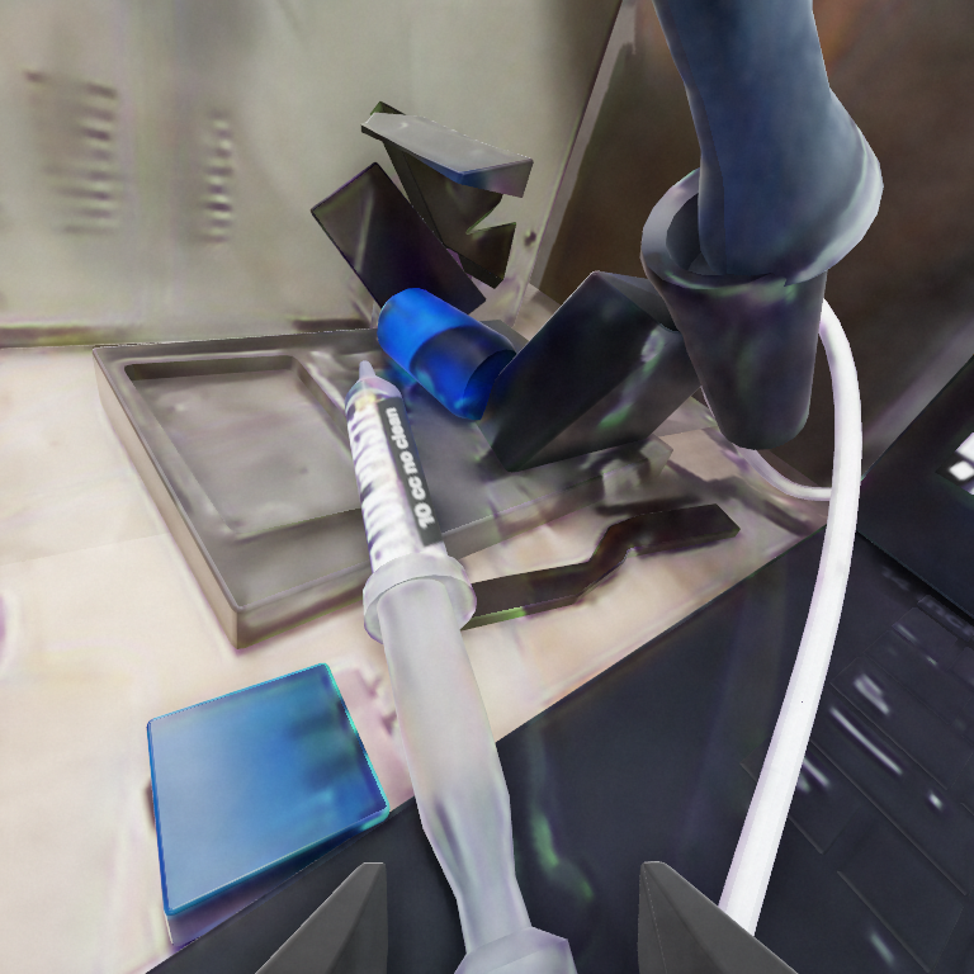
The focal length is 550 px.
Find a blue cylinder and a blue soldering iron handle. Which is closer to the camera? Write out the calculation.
Blue cylinder: pixel (406, 321), depth ≈ 17.4 cm
Blue soldering iron handle: pixel (827, 180), depth ≈ 7.9 cm
Depths: 7.9 < 17.4
Closer: blue soldering iron handle
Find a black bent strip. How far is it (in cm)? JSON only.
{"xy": [576, 586], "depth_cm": 14.8}
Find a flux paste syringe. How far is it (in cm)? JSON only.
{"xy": [435, 656], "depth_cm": 8.8}
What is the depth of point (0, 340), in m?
0.163
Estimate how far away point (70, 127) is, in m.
0.143
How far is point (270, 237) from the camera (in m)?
0.190
